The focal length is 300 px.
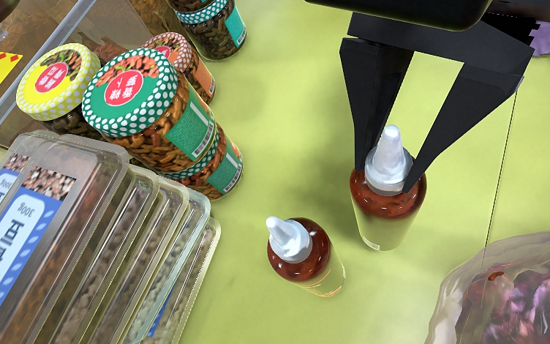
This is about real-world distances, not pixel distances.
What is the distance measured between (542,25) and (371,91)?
0.434 metres

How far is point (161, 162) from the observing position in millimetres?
322

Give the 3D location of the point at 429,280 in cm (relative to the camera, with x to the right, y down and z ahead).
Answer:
(16.9, 11.9, 32.5)

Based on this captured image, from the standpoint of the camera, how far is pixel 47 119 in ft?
1.045

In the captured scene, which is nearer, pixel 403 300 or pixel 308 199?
pixel 403 300

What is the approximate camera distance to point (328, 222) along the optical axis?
15.04 inches

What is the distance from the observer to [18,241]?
22.2 cm

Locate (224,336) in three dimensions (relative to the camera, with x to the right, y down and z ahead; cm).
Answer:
(-6.0, 19.7, 36.0)

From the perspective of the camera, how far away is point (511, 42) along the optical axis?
105 mm

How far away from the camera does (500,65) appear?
10.7 cm

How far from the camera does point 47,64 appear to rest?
0.341m

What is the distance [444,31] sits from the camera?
11.6 cm

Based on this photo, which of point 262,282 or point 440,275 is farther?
point 262,282

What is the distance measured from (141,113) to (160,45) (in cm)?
25.9

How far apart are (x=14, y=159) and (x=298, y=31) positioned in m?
0.457

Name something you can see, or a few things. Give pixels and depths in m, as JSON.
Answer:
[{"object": "snack tub", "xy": [122, 313], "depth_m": 0.282}, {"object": "green lidded jar", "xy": [181, 137], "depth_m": 0.305}]

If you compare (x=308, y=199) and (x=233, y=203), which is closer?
(x=308, y=199)

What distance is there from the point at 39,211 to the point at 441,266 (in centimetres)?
38.3
